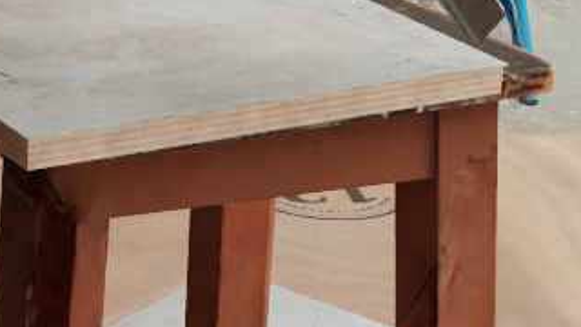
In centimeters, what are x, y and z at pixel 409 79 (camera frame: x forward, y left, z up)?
(99.8, -5.7, 4.1)

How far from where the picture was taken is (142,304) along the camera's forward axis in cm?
189.7

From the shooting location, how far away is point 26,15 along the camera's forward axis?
41.26 inches

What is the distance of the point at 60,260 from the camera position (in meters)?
0.998

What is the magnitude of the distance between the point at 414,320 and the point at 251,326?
0.241m

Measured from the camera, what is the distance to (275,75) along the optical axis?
988mm

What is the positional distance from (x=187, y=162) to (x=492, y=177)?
18.2 cm

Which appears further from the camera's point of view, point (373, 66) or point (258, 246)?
point (258, 246)

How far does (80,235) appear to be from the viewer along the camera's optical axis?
1.001m

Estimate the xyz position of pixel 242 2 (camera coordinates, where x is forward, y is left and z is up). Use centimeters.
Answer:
(109.8, 2.5, 8.5)

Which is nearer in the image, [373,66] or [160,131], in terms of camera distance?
[160,131]

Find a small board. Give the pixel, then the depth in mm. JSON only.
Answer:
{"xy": [193, 77], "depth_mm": 976}

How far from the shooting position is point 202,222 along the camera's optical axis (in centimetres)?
132.7

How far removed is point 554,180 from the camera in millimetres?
2279

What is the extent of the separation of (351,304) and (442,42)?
89.7cm

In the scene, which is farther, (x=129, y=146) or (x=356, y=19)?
(x=356, y=19)

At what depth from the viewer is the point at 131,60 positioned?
992 mm

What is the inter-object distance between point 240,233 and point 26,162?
1.430 ft
